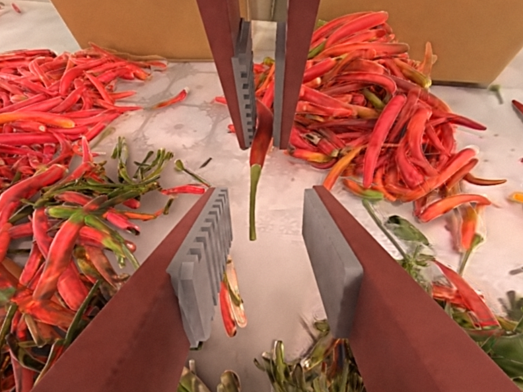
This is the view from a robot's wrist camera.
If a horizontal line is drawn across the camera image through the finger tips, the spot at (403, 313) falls below it.
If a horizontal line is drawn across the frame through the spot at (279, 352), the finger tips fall above it.
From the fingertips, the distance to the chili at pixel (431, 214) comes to 17 cm.
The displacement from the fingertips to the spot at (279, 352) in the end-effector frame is 1 cm to the right, 10 cm down and 1 cm forward.
